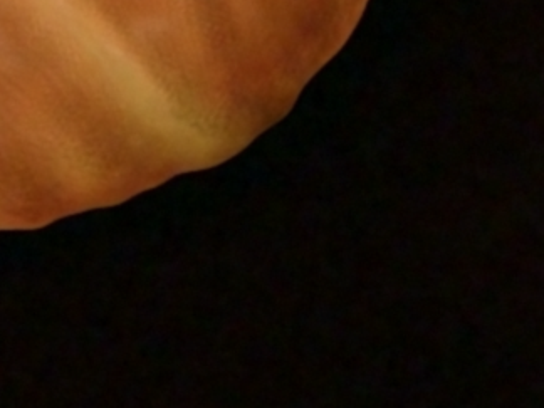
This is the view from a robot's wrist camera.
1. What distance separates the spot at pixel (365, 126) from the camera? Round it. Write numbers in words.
thirty-one centimetres
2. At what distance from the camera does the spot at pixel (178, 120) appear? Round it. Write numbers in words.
twenty-nine centimetres
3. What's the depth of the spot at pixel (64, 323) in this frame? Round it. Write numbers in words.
thirty centimetres
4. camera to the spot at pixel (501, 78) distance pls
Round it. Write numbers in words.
thirty-one centimetres
